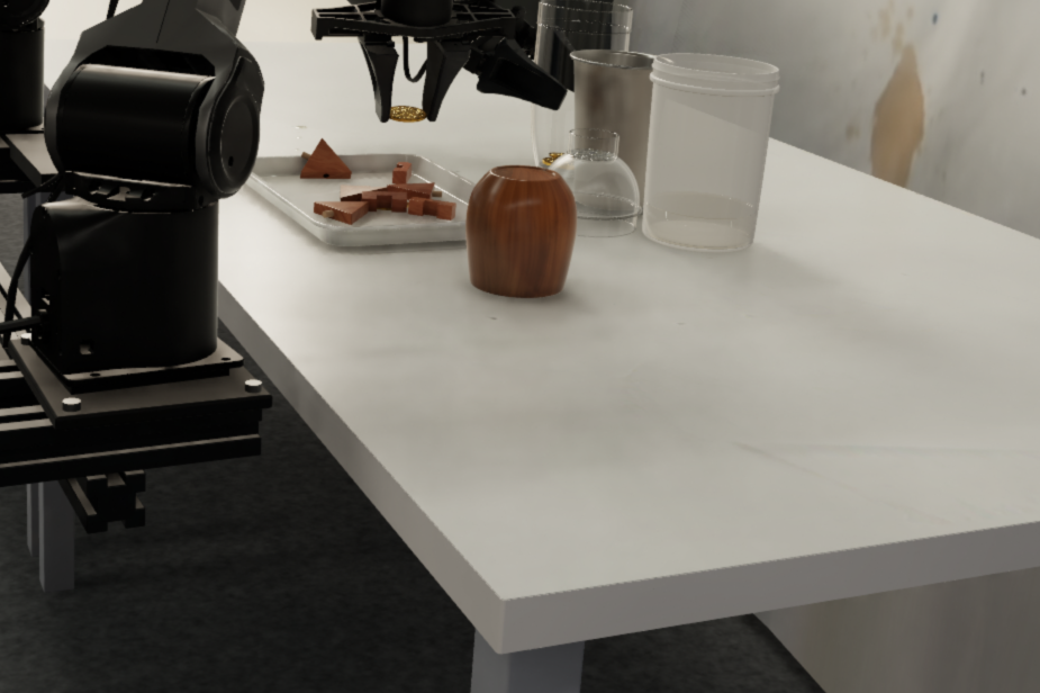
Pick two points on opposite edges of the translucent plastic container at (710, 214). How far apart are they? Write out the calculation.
Physical size ≈ 9.1 cm
Opposite edges: (647, 148), (765, 158)
Apparent size = √((765 − 647)² + (158 − 148)²) = 118 px
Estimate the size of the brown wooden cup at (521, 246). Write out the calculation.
Physical size ≈ 9.4 cm
Opposite edges: (521, 165), (521, 297)
Apparent size = 297 − 165 = 132 px
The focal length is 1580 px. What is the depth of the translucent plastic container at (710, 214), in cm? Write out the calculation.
Distance from the camera = focal length × physical size ÷ apparent size = 1580 × 9.1 ÷ 118 = 121.8 cm
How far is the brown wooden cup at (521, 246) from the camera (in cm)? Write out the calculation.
Distance from the camera = focal length × physical size ÷ apparent size = 1580 × 9.4 ÷ 132 = 112.5 cm
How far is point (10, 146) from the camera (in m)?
1.31
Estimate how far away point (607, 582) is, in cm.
68.2
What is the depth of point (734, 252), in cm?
123.4
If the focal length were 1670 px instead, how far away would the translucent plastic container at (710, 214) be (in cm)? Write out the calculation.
Distance from the camera = focal length × physical size ÷ apparent size = 1670 × 9.1 ÷ 118 = 128.8 cm
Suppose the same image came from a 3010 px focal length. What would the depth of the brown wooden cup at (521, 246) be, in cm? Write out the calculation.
Distance from the camera = focal length × physical size ÷ apparent size = 3010 × 9.4 ÷ 132 = 214.3 cm
